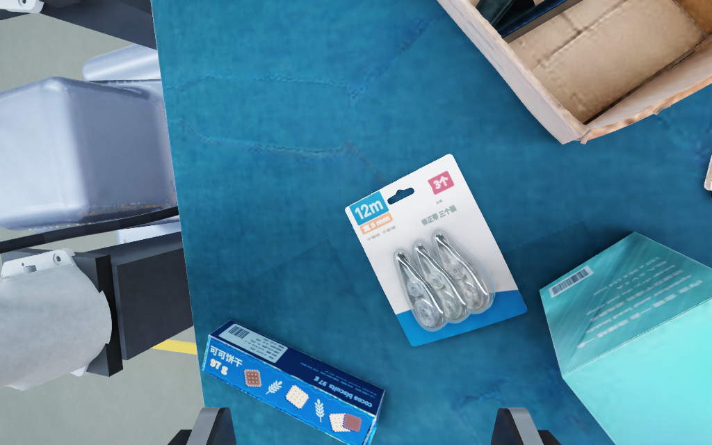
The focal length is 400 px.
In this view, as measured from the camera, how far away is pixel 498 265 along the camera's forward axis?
0.38 m

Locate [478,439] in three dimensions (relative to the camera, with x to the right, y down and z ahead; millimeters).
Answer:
(125, 221, 408)

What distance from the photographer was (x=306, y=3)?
40.6 cm

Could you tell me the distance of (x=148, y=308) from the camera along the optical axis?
0.61 m

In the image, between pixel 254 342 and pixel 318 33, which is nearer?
pixel 318 33

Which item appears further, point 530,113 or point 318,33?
point 318,33

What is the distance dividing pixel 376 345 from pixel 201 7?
42.1 cm

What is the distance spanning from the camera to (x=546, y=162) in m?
0.35

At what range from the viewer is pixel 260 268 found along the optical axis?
0.47 m

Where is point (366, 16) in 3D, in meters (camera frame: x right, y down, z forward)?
(0.010, -0.199, 0.387)

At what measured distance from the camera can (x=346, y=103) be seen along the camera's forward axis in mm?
407

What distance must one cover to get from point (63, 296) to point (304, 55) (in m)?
0.43

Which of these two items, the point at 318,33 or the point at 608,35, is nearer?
the point at 608,35

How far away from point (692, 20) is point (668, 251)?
17.8 cm

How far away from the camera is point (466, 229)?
0.38 meters

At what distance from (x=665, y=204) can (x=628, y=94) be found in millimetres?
93

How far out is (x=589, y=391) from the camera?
22.1 cm
